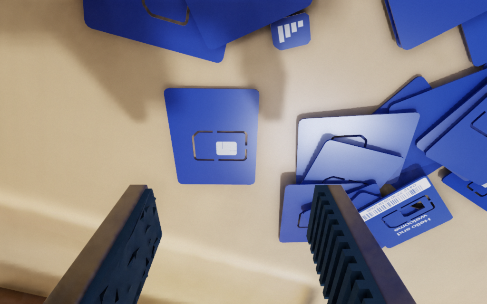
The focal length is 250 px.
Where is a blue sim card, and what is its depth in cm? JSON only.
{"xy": [106, 19], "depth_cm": 9.6}
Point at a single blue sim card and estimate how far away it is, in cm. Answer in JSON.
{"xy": [198, 112], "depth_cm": 11.7}
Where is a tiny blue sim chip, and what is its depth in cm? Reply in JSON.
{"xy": [293, 25], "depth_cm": 9.7}
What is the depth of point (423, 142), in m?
0.123
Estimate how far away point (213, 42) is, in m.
0.099
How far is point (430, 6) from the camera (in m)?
0.089
